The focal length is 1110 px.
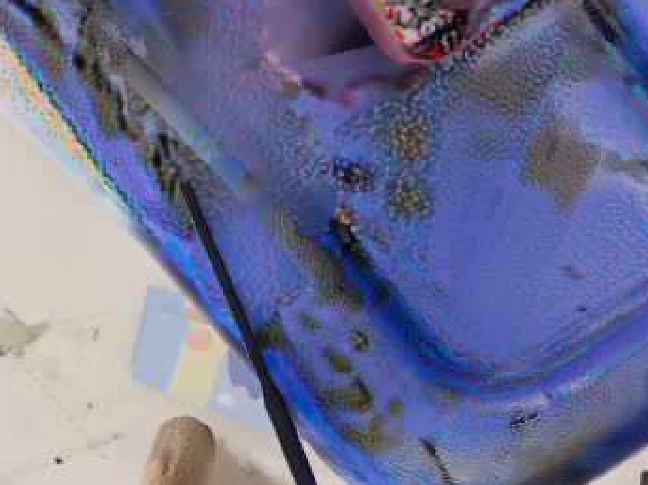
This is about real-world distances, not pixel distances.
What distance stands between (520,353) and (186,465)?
34.8cm

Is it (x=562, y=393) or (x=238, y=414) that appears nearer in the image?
(x=562, y=393)

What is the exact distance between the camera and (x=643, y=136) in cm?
25.3

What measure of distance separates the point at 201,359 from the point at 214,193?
15.12 inches

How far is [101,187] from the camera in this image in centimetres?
25.8

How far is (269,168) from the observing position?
10.13 inches

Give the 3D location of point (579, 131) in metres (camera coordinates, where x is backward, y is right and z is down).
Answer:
(-0.252, 0.056, -0.024)

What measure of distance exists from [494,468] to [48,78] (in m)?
0.138

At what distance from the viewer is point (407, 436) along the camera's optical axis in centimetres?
26.4

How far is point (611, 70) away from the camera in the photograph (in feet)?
0.819

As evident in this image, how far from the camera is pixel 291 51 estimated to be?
248 mm

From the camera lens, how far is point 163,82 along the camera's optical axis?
0.824 ft

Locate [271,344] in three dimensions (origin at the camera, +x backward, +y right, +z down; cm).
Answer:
(-26.1, -1.3, 2.4)

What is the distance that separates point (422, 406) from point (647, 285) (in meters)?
0.059

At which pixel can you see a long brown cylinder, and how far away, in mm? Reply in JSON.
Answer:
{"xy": [178, 472], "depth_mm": 570}

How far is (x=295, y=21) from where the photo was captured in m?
0.247
